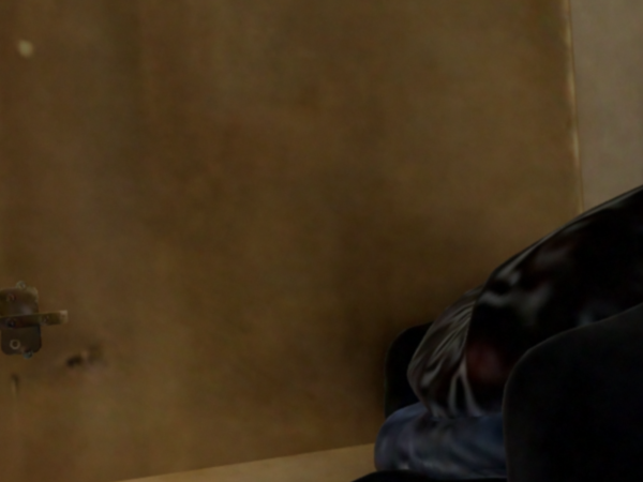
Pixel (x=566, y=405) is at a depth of 0.231 meters.
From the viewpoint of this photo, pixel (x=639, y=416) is 0.200 meters away.
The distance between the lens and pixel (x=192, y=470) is 0.543 meters.
